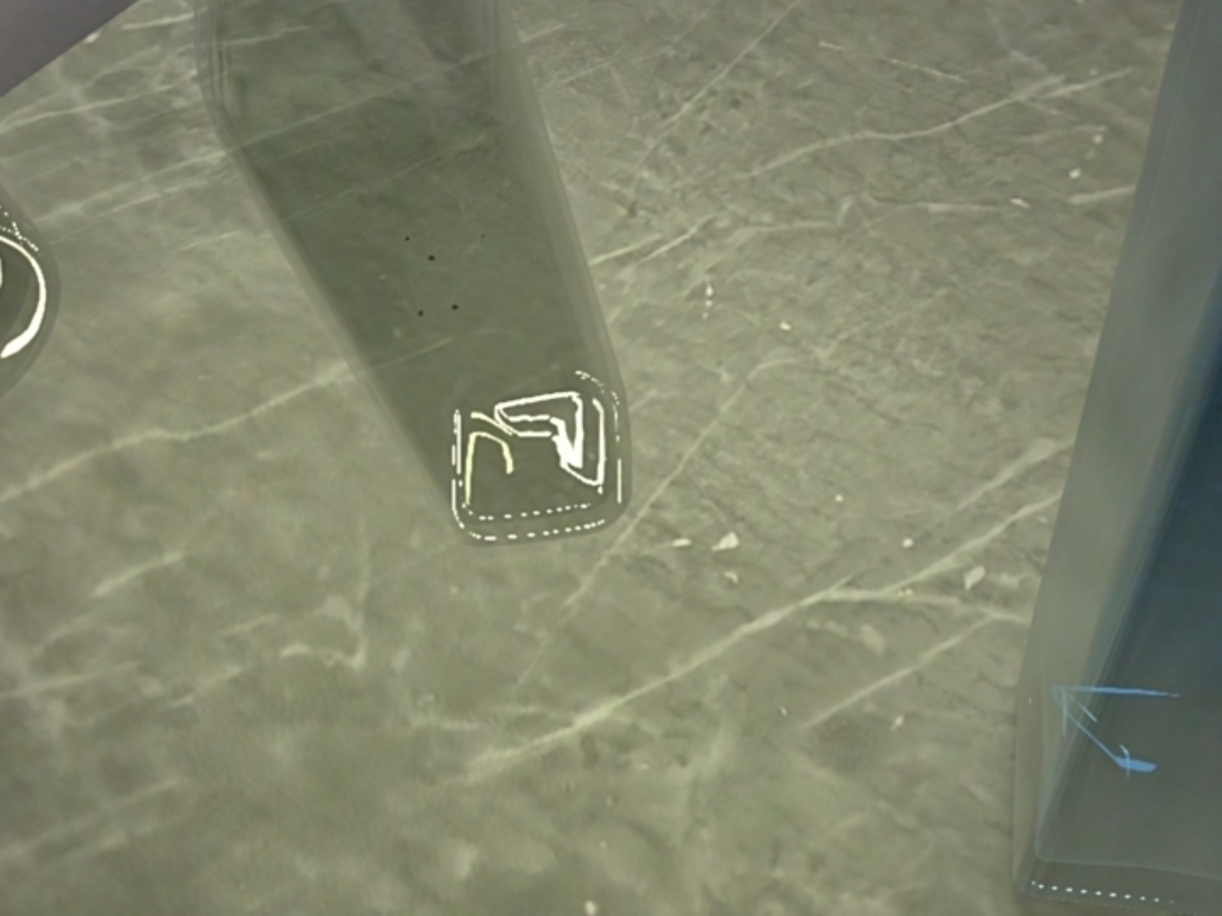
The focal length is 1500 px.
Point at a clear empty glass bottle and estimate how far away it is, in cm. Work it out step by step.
Pixel: (467, 301)
Edge pixels: (263, 220), (549, 134)
Size in pixels = √((549 − 263)² + (220 − 134)²) = 299 px
True size ≈ 6.3 cm
Depth = focal length × true size / size in pixels = 1500 × 6.3 / 299 = 31.6 cm
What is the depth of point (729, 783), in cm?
38.1
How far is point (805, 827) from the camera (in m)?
0.37
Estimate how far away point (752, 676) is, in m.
0.39
